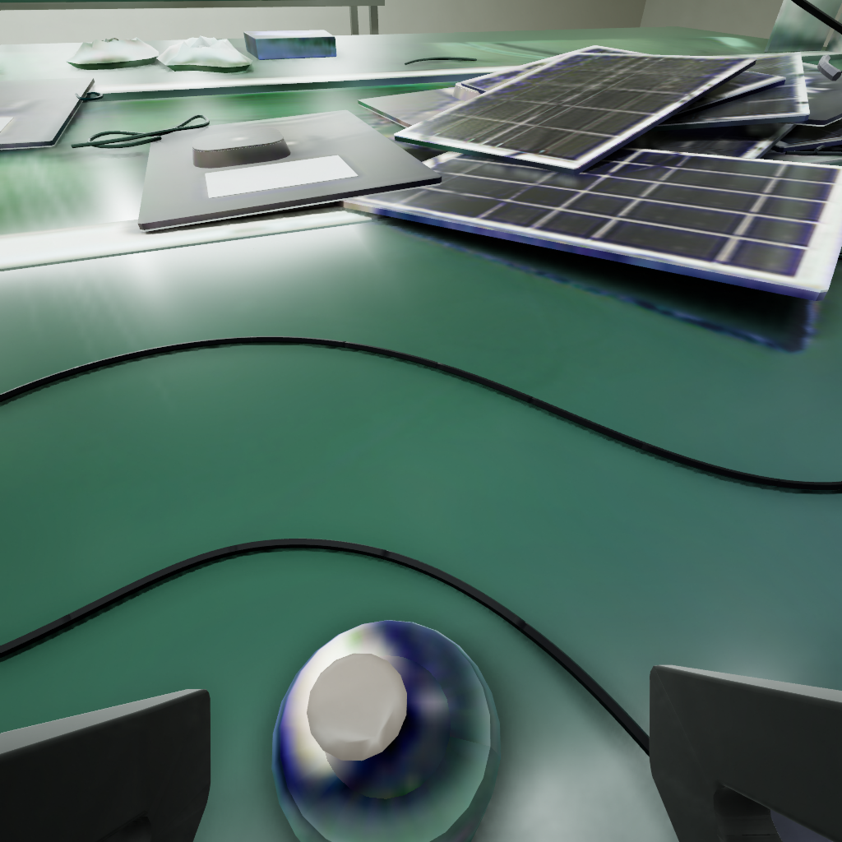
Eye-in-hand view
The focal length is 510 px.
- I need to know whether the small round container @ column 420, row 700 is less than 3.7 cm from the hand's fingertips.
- yes
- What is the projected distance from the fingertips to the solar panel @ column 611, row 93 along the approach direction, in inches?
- 12.6 in
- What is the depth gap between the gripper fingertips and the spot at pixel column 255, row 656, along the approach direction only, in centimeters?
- 3.8 cm
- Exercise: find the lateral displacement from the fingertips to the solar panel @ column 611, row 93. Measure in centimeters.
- right by 14.2 cm
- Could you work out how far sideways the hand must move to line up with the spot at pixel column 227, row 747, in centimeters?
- left by 3.7 cm
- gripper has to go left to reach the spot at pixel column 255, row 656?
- yes
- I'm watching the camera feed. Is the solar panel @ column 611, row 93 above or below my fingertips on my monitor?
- above
